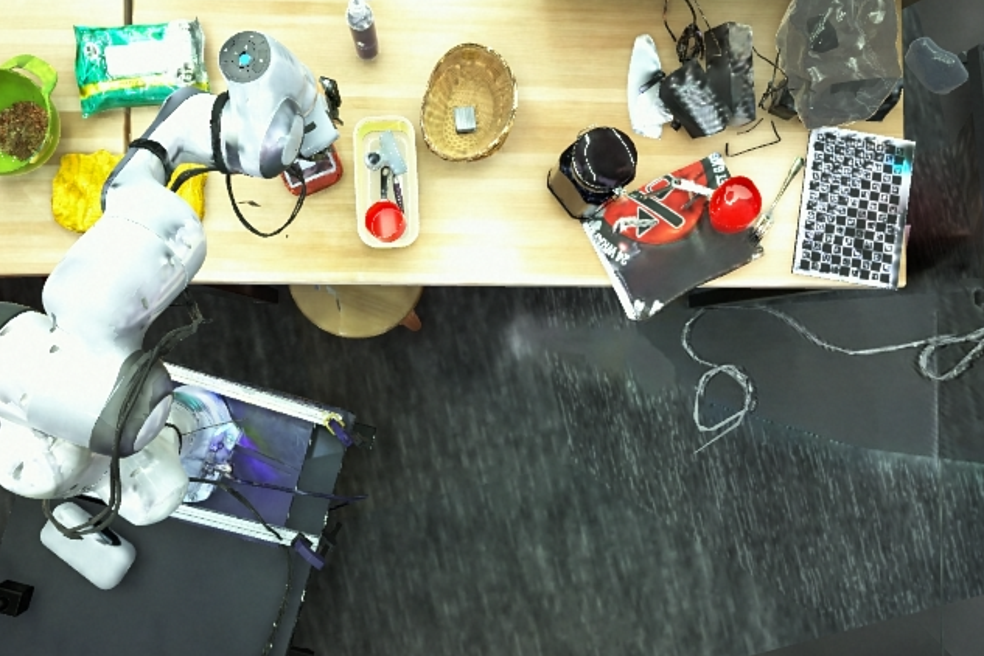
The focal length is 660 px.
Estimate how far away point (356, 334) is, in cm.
158.7
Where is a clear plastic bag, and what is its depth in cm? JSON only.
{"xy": [840, 67], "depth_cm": 120.6}
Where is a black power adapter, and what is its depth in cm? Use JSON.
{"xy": [692, 86], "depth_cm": 124.7}
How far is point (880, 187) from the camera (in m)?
1.319
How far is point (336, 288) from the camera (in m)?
1.587
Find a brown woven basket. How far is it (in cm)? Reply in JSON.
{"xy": [496, 103], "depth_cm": 127.1}
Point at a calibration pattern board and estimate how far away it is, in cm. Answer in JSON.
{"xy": [846, 223], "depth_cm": 131.3}
